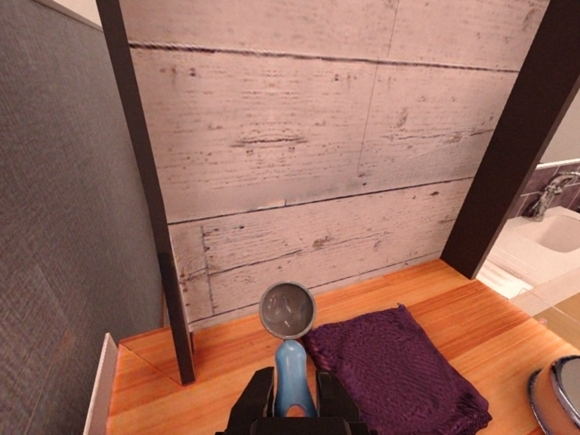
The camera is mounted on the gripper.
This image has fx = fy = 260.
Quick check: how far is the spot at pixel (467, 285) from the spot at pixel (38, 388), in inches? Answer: 17.6 inches
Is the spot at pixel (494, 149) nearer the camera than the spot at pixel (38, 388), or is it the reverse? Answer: the spot at pixel (38, 388)
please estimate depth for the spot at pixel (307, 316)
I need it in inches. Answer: 6.7 inches
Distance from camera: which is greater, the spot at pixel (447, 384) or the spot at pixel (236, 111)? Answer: the spot at pixel (447, 384)
